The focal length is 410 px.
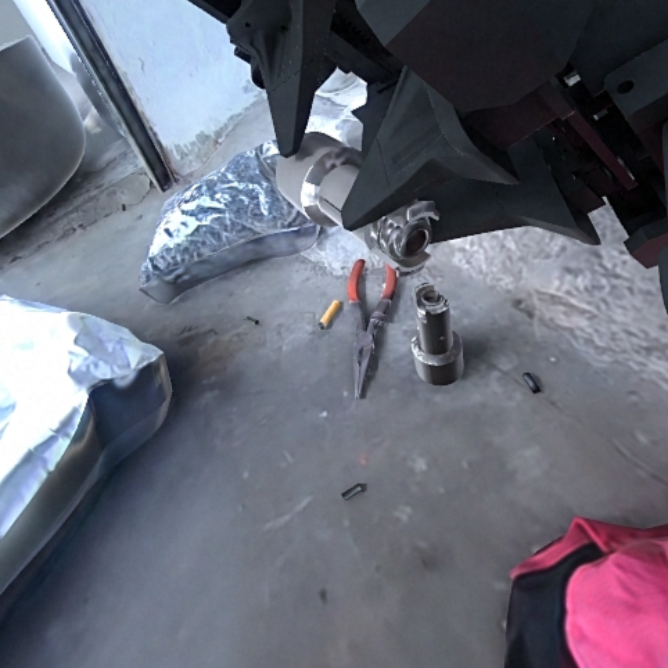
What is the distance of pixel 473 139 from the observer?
0.318ft

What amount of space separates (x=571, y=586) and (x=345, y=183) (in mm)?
226

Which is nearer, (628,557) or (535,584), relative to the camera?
(628,557)

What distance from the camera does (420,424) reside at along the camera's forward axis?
1.115 feet

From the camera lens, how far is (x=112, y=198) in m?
0.711

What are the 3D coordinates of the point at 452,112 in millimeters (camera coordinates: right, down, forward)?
(29, -56, 96)

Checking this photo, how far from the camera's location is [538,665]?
0.774 ft

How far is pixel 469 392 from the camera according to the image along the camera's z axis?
0.348 meters

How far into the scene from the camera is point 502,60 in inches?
2.85

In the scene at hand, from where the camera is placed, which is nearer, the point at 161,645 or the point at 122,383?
the point at 161,645

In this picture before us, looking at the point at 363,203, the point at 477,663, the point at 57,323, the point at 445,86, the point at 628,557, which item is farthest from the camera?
the point at 57,323

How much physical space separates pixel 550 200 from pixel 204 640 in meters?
0.323

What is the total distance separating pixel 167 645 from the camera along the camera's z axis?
293mm

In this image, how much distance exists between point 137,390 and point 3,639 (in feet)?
0.621

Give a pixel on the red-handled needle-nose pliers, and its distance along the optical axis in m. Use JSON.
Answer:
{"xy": [362, 351], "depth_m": 0.384}

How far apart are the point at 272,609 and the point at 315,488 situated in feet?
0.246

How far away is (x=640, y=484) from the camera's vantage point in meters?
0.289

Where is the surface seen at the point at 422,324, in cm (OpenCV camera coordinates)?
(6.2, -1.1, 31.0)
